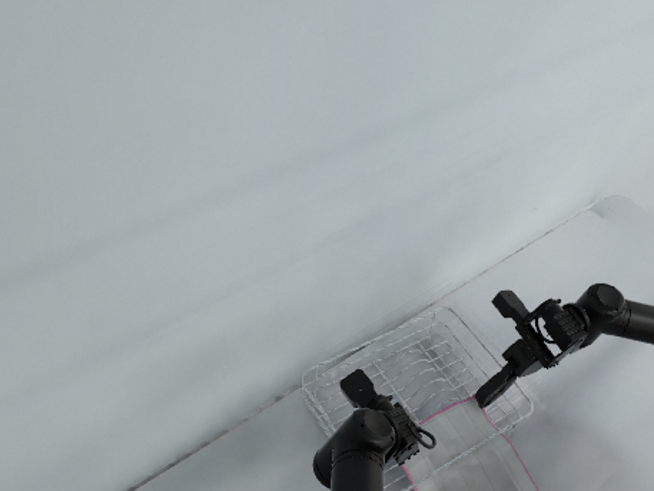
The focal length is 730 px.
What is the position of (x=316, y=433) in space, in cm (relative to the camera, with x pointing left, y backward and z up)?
(1.9, -147.6, -37.9)

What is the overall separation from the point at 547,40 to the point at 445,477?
825 millimetres

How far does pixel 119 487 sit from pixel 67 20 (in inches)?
36.62

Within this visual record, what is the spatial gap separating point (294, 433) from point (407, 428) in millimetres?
392

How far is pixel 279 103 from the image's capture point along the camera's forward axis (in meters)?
0.901

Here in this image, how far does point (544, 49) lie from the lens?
1.267m

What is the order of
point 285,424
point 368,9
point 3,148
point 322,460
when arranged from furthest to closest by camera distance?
point 285,424 > point 322,460 > point 368,9 > point 3,148

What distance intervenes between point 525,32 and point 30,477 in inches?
40.59

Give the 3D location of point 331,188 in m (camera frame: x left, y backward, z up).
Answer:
(-0.007, -1.111, 0.086)

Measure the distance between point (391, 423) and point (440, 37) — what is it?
0.573 m

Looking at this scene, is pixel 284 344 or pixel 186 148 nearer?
pixel 186 148

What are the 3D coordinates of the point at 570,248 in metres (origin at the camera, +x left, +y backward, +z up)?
(-0.670, -1.981, -0.008)

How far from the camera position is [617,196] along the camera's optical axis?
217.4cm

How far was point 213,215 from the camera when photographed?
965 mm

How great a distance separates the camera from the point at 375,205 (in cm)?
124.2

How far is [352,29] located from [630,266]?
4.523ft

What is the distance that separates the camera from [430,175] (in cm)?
130.2

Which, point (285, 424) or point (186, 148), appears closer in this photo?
point (186, 148)

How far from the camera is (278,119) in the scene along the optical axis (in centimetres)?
91.9

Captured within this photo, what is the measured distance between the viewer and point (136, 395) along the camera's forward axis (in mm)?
1144

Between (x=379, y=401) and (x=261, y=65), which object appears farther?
(x=379, y=401)

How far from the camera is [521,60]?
1.240 meters

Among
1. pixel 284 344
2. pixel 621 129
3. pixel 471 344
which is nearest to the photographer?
pixel 284 344
